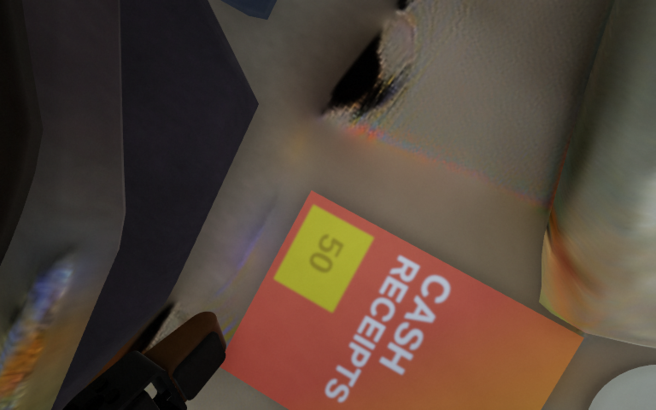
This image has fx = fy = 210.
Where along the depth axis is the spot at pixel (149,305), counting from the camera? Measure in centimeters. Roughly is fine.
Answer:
11 centimeters.
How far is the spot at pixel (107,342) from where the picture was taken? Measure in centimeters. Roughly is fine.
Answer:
11 centimeters.
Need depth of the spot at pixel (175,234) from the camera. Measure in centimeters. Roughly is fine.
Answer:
10 centimeters.
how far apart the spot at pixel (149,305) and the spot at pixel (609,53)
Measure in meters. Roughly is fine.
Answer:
0.24 meters.
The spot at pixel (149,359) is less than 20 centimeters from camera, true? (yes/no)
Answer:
Yes.
